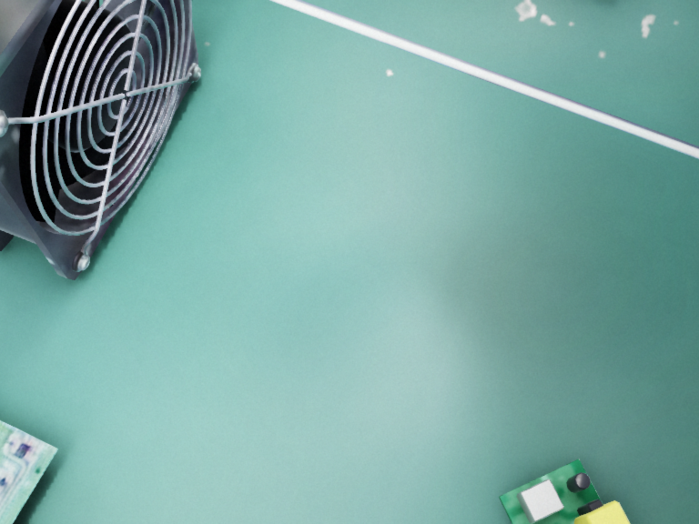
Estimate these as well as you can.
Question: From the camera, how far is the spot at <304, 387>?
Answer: approximately 328 mm

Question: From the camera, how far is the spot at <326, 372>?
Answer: approximately 331 mm

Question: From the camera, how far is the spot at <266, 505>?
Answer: approximately 310 mm

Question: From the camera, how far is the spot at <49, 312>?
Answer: approximately 335 mm

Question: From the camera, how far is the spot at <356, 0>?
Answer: approximately 407 mm

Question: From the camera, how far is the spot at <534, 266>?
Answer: approximately 355 mm

